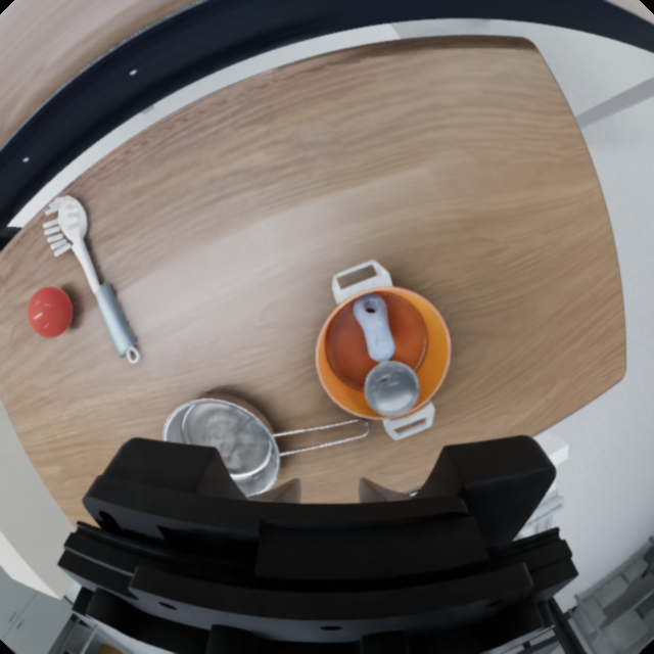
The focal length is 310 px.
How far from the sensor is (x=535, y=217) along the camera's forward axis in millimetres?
206

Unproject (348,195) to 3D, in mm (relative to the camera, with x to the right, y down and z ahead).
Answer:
(15, -93, 206)

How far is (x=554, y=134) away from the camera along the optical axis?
19.1cm

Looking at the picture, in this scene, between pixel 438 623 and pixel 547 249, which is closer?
pixel 438 623

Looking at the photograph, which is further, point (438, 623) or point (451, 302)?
point (451, 302)

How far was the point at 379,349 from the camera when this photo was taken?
0.19 meters

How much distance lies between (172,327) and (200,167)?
0.414ft

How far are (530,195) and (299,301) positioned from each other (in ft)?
0.69

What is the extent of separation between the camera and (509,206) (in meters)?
0.21

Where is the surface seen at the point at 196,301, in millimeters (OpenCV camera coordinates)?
(-98, -19, 220)

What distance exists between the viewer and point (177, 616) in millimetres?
26

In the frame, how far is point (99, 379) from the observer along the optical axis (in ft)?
0.77

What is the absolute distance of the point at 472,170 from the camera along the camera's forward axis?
0.659ft

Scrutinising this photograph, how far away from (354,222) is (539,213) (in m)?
0.16

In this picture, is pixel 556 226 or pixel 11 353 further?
pixel 11 353

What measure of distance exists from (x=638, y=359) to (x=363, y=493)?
1.74 meters

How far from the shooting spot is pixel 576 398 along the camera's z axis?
0.773ft
